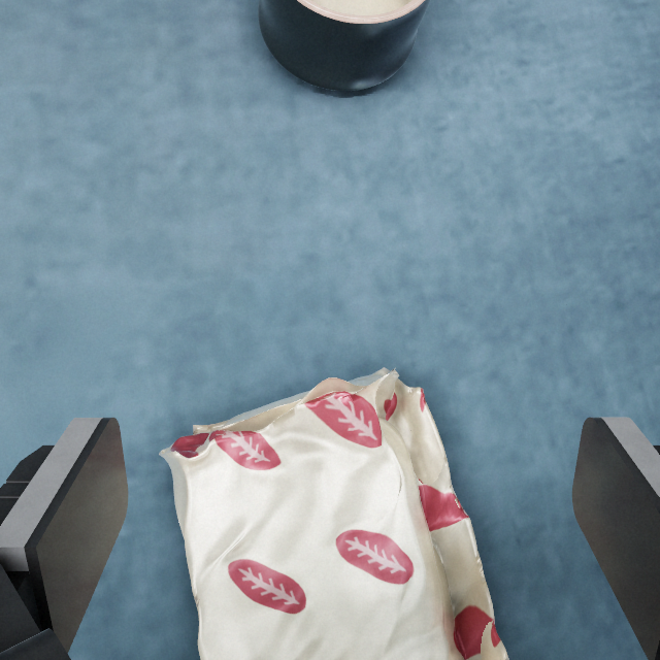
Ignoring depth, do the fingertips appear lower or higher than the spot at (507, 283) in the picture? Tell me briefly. The fingertips are lower in the picture.
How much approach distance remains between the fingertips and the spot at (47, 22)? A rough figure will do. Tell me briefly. 14 cm ahead.
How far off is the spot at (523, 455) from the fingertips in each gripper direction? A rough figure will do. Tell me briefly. You'd move 6 cm right, 5 cm down and 7 cm forward.
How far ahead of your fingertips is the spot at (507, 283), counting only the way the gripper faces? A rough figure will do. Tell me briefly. 11 cm along the approach axis.
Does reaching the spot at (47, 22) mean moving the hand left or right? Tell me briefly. My answer: left.
